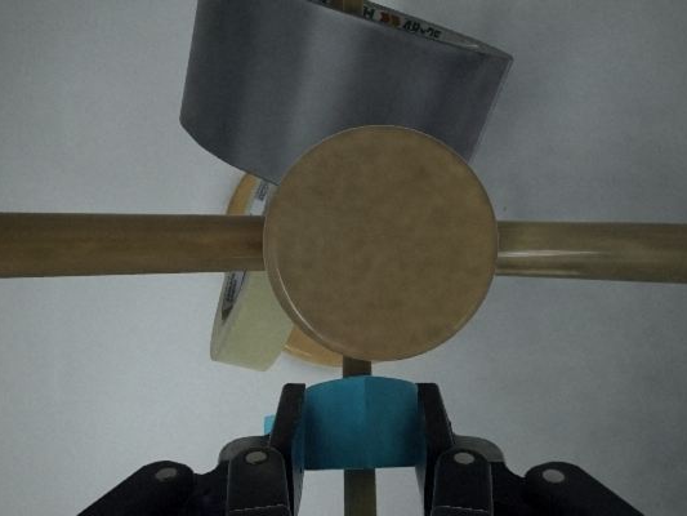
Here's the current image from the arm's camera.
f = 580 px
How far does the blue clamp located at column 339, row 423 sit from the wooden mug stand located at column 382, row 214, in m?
~0.10 metres
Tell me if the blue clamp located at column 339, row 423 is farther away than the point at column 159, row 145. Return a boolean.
False
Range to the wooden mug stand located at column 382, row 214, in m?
~0.06 metres
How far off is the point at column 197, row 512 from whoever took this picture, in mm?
~123 millimetres
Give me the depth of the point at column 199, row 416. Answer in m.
~0.40 metres
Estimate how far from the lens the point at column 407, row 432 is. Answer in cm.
~15 centimetres
